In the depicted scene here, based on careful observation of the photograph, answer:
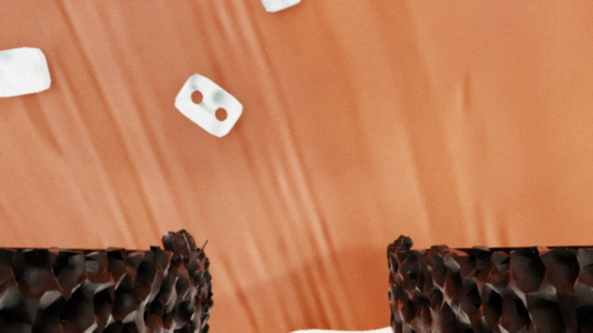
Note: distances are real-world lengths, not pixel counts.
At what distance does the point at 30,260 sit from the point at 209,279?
51 millimetres

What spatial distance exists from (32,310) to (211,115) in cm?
9.5

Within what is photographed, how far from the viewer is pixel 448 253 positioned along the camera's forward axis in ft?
0.167

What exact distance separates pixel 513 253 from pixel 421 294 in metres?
0.028

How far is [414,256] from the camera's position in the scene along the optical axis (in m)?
0.065

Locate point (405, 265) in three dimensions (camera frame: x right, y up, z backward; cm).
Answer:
(1.8, -1.7, -6.9)

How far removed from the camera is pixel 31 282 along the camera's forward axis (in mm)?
31

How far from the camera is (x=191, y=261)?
70mm

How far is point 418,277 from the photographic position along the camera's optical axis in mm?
63

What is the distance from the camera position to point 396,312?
7.3cm

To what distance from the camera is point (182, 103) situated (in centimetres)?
12.1

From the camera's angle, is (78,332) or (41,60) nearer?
(78,332)

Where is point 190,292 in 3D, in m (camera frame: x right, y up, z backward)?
(-0.017, -0.021, -0.068)

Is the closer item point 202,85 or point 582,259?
point 582,259

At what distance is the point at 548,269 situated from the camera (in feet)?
0.105

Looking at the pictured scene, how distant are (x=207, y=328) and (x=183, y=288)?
1.8 centimetres

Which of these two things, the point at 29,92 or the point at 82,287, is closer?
the point at 82,287
